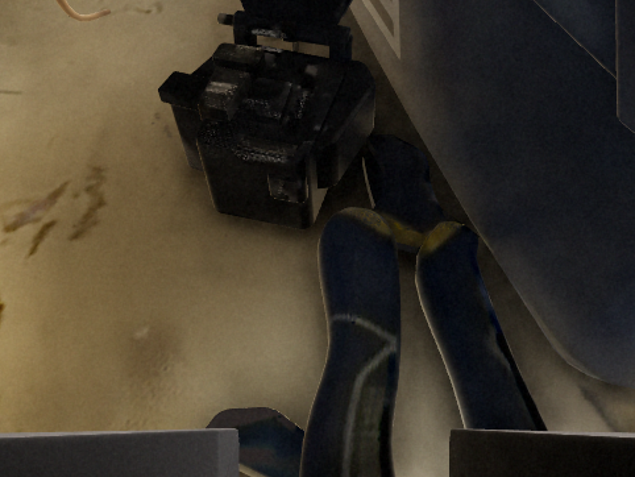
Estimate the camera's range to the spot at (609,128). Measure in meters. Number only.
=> 0.115
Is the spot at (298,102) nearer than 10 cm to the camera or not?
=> No
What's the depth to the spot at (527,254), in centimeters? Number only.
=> 17.1
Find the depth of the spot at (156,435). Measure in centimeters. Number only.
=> 6.6
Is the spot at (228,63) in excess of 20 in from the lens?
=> No
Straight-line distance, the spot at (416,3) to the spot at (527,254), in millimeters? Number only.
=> 82
